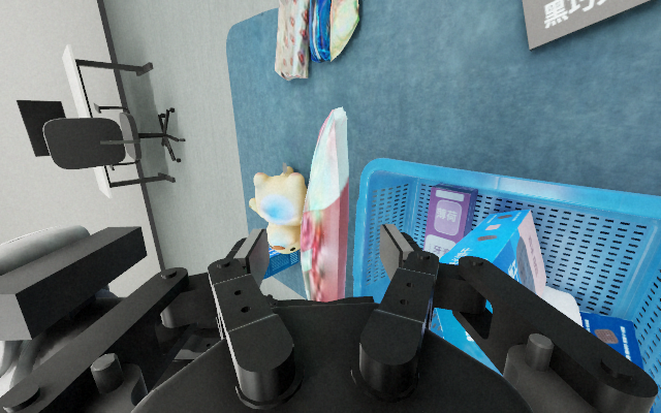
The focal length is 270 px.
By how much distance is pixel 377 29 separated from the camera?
0.431 meters

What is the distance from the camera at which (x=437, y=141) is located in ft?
1.337

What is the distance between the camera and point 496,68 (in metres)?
0.337

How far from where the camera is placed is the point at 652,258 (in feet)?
0.915

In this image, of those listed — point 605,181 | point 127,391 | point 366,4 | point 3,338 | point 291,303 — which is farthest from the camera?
point 366,4

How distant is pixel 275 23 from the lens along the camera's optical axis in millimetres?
587

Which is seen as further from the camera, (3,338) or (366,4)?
(366,4)

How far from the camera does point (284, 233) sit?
23.20 inches

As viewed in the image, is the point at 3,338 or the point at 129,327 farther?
the point at 3,338

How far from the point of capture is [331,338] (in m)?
0.070

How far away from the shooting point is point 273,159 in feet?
2.330

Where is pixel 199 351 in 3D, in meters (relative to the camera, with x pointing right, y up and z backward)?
(-0.081, -0.090, -0.165)

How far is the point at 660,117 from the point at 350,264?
489 mm

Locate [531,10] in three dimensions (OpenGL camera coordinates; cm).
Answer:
(22.1, 21.5, -29.4)

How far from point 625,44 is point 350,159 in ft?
1.221

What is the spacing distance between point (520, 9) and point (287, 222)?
0.497 m

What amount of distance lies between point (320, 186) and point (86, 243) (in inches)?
6.60
